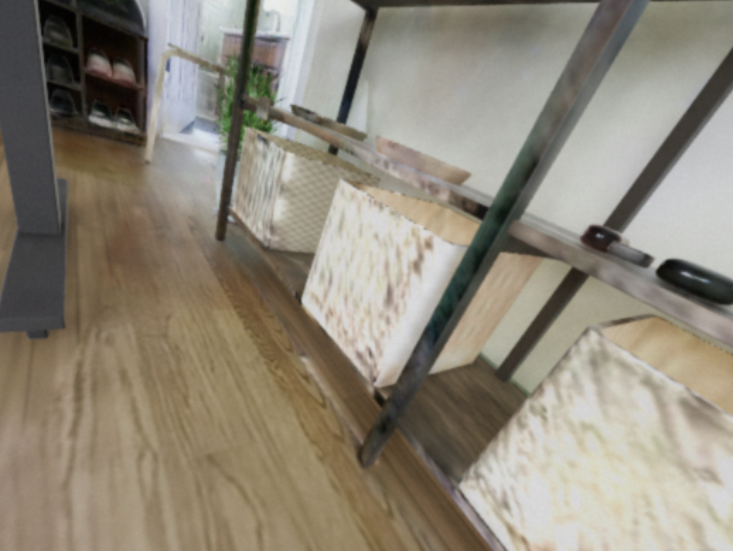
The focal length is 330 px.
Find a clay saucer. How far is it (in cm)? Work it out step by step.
Position in the image: (453, 177)
Edges: (376, 143), (465, 180)
Span in pixels = sqrt((465 - 376)^2 + (180 - 143)^2) = 96 px
True span: about 16.1 cm
Distance from the camera = focal length * true span / span in pixels = 330 * 16.1 / 96 = 55.3 cm
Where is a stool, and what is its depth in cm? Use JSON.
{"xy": [162, 63], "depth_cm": 130.3}
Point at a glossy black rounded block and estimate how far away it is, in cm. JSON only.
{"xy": [696, 278], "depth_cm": 26.6}
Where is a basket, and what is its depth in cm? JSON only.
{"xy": [641, 466], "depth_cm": 26.5}
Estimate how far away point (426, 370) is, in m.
0.435
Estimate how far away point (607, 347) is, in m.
0.280
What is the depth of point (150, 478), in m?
0.413
